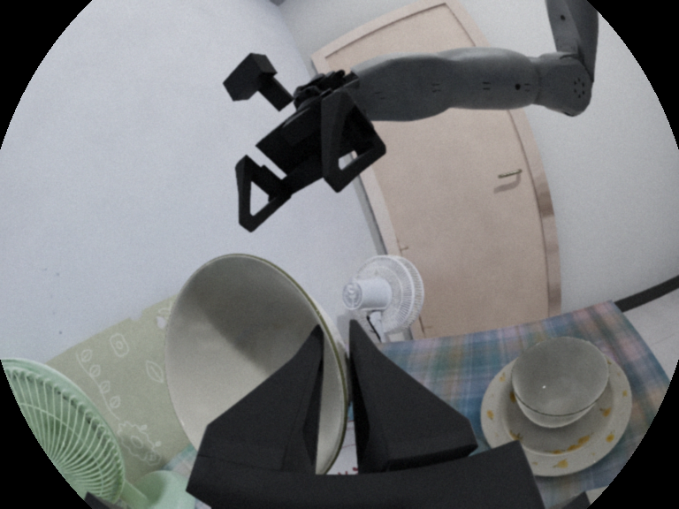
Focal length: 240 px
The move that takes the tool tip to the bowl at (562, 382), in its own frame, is 0.30 m right, 0.16 m down and 0.02 m forward.
